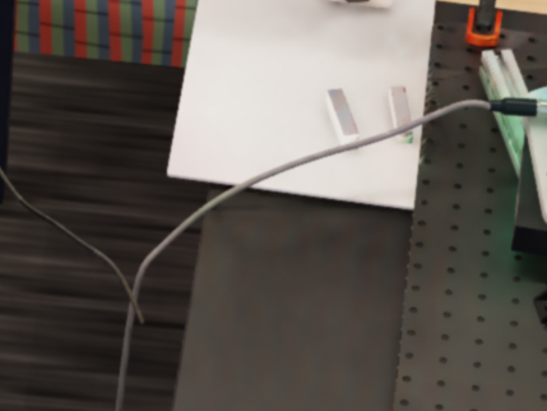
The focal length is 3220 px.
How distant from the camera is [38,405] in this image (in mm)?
3481

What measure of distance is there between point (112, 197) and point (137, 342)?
24.1 cm

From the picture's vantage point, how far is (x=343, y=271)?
2507mm

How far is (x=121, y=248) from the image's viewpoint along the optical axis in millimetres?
3680

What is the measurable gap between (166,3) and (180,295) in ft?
1.38

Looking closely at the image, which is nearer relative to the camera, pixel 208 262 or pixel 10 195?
pixel 208 262

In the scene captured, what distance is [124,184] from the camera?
3762mm

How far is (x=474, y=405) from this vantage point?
239.0cm

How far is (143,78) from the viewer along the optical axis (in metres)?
3.91

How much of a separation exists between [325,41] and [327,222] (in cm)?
22.0

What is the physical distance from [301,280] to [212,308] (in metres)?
0.08

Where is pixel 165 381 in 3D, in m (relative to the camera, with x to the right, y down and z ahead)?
(-0.119, 0.192, 3.527)

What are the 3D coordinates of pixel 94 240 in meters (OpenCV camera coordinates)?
(-0.204, 0.040, 3.685)

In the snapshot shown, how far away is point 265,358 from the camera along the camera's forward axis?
2.43 metres

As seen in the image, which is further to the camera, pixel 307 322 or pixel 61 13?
pixel 61 13

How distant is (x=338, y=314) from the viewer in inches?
97.21

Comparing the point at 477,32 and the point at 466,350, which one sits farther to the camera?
the point at 477,32
